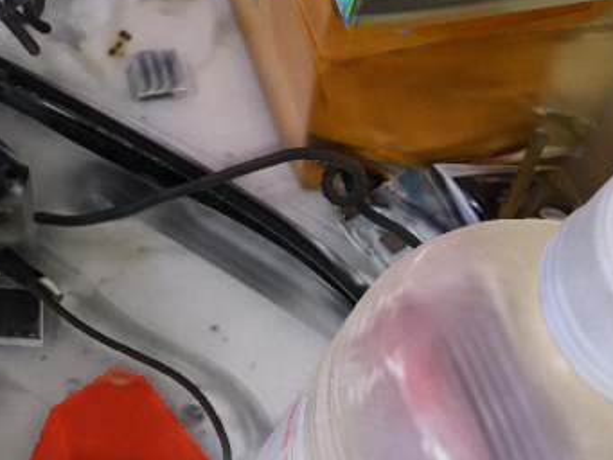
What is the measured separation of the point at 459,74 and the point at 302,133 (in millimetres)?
53

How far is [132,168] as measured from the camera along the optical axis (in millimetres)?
351

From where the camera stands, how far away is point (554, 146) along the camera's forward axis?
370mm

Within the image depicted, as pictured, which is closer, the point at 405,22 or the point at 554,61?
the point at 405,22

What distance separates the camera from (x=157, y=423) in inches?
12.20

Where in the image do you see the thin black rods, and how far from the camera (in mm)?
(8, 72), 362 mm

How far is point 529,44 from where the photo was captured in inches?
12.18

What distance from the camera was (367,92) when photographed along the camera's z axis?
1.031ft

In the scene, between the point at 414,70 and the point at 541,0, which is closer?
the point at 541,0

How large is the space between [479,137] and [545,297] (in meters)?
0.220

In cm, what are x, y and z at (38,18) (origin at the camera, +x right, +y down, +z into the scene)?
(-9.2, -7.2, 37.2)

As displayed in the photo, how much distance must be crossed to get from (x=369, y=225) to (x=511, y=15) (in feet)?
0.268

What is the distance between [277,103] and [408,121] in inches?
1.97

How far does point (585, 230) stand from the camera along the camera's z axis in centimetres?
13.1

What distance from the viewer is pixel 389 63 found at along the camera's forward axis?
12.00 inches

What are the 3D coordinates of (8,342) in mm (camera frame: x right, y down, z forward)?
(-87, 33, 319)

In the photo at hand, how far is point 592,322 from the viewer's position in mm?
130

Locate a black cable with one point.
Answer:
[355, 191]

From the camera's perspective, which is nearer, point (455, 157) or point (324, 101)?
point (324, 101)
